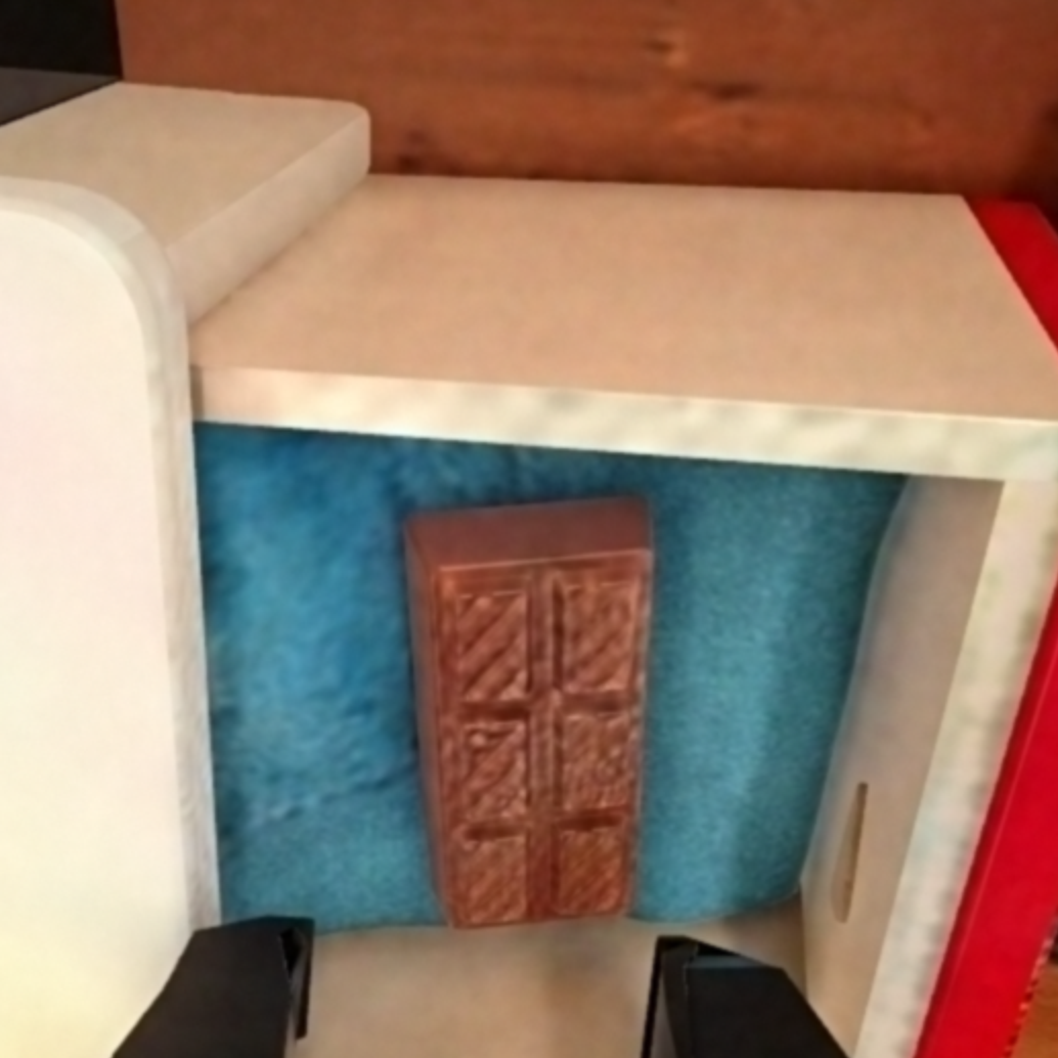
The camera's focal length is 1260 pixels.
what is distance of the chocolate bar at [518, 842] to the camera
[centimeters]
17.6 centimeters

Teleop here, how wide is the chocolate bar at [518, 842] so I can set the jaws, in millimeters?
31 millimeters

